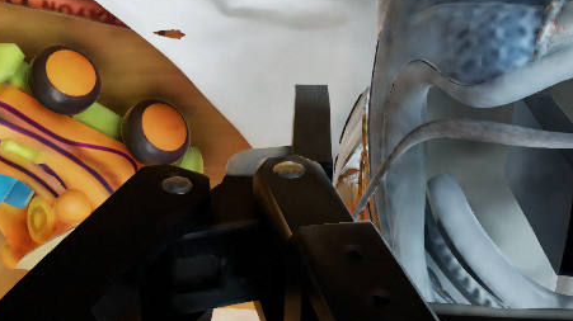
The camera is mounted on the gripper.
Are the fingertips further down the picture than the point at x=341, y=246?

No.

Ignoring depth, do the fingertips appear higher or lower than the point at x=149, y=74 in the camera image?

In the camera image, the fingertips appear lower than the point at x=149, y=74.

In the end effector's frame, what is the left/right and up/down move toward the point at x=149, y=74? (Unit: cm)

You'd move 8.5 centimetres to the left and 4.1 centimetres down.

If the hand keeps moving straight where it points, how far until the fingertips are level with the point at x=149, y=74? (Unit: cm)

12.8 centimetres forward.

